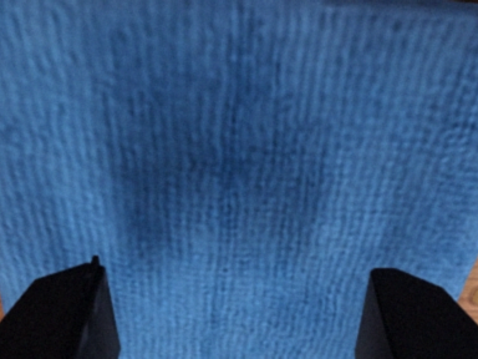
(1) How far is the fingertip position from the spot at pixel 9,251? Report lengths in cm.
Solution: approximately 5 cm
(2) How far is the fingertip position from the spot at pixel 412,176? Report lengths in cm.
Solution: approximately 4 cm
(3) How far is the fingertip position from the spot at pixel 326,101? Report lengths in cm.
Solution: approximately 4 cm
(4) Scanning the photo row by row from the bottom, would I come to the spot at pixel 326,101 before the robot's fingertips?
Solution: no
